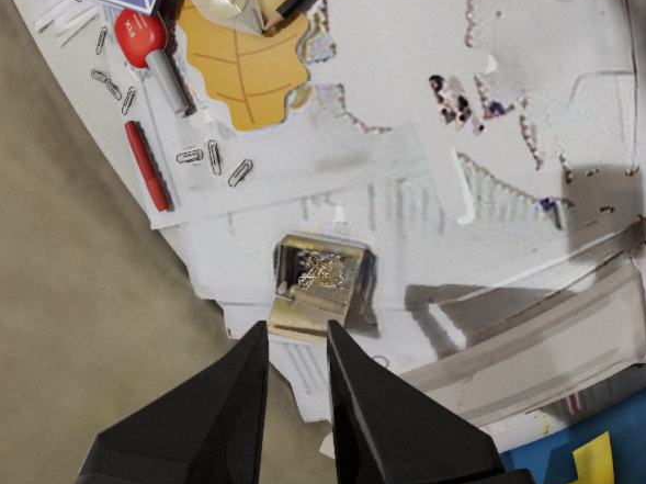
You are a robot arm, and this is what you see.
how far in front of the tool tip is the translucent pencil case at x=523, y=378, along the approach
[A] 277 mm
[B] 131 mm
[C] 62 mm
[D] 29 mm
D
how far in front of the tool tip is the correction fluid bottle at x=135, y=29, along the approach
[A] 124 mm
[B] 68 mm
A
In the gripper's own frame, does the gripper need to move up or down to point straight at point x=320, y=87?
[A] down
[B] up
B
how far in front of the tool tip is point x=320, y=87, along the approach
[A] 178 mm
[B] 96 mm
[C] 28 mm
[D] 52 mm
B
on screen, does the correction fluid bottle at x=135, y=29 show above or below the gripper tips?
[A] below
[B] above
B
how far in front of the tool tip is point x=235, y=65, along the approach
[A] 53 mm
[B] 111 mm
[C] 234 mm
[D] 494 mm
B
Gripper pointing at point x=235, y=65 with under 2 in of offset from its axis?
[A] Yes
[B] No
B
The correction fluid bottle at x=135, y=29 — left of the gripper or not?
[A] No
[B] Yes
B
